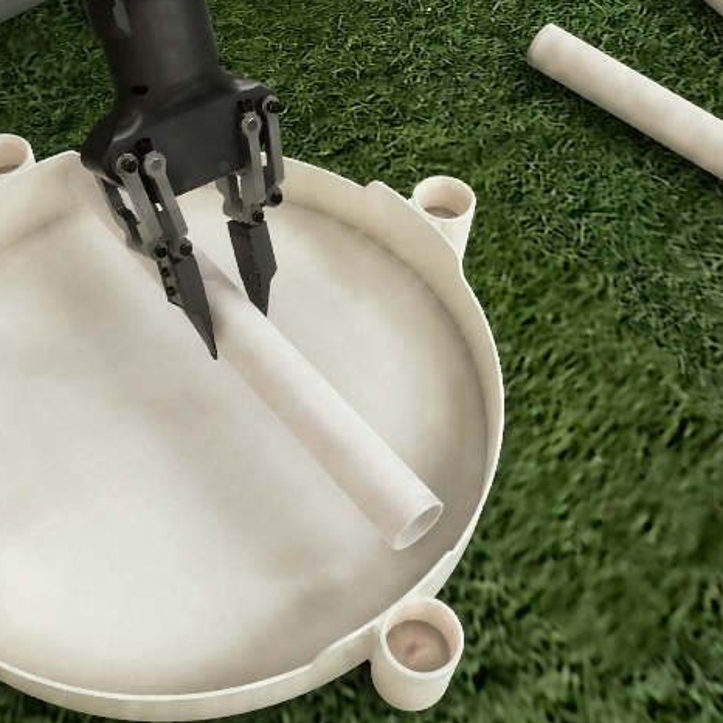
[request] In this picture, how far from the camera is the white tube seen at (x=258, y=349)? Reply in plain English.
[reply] Somewhere near 19.5 inches.
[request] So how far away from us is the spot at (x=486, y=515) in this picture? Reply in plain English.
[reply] I'd say 20.3 inches.
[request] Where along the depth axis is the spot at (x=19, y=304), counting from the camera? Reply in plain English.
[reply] The spot at (x=19, y=304) sits about 22.3 inches away.
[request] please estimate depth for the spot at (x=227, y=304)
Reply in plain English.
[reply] Estimated at 20.0 inches.
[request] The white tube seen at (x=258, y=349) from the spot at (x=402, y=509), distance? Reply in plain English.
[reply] I get 4.2 inches.
